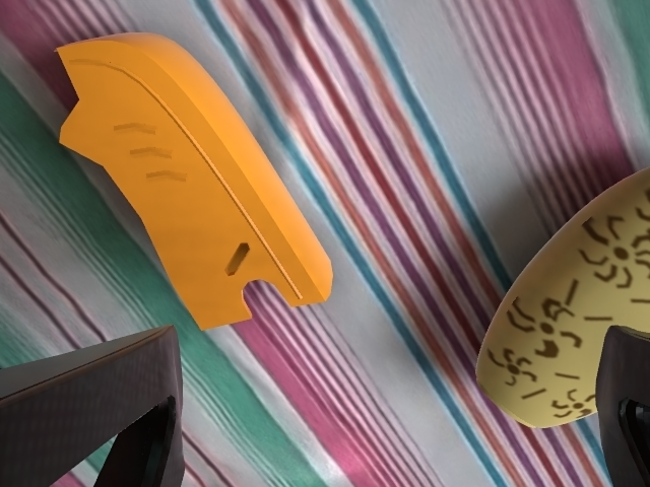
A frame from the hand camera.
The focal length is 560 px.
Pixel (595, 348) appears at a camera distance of 12.5 cm.
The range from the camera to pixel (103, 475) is 7.5 cm.
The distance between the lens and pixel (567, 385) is 13.1 cm.
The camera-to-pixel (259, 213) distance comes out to 11.8 cm.
